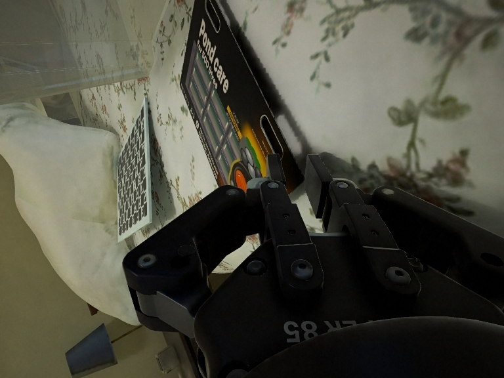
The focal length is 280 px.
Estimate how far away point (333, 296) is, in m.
0.078
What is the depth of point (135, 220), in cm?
48.9
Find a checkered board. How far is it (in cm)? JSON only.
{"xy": [137, 184], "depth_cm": 48.3}
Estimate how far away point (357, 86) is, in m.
0.148
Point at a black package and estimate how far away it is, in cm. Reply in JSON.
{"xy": [235, 137], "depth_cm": 22.7}
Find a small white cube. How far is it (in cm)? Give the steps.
Position in the image: (164, 356)
Endpoints: (158, 363), (177, 355)
Span in the image = √((177 - 158)² + (363 - 355)²) = 21 px
Real span ≈ 10.9 cm
Depth = focal length × real span / span in the image = 280 × 10.9 / 21 = 145.3 cm
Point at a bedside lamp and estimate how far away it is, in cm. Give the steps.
Position in the image: (90, 354)
Endpoints: (92, 332), (117, 363)
Span in the image = √((117 - 92)² + (363 - 332)²) = 40 px
Real span ≈ 20.4 cm
Depth = focal length × real span / span in the image = 280 × 20.4 / 40 = 142.8 cm
